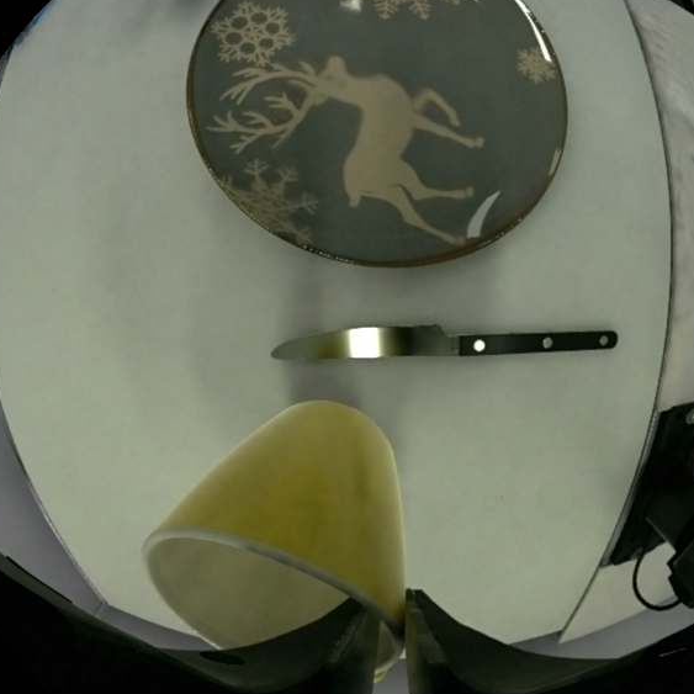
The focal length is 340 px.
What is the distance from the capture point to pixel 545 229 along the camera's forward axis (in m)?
0.17

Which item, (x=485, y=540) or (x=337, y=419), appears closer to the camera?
(x=337, y=419)

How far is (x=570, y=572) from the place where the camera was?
0.790ft

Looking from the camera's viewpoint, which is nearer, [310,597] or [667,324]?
[310,597]

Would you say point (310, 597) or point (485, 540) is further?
point (485, 540)

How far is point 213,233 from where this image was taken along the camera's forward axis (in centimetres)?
19.5

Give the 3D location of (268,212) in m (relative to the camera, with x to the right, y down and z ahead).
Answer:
(-0.039, -0.064, 0.152)

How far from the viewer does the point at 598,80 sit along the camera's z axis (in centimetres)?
13.7

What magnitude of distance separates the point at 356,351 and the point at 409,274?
55 millimetres

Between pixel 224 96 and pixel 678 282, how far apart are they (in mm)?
321

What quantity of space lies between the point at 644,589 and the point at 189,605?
540 millimetres

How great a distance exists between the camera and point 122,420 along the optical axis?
0.786 feet

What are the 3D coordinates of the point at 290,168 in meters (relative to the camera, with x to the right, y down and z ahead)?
(-0.031, -0.090, 0.154)

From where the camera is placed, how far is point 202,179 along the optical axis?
18.7cm

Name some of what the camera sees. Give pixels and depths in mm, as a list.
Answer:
- knife (367, 343): 199 mm
- grey plate (444, 158): 161 mm
- yellow mug (313, 523): 74 mm

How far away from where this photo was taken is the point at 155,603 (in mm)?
320

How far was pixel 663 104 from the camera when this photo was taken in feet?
0.41

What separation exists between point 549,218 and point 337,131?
13.5 centimetres
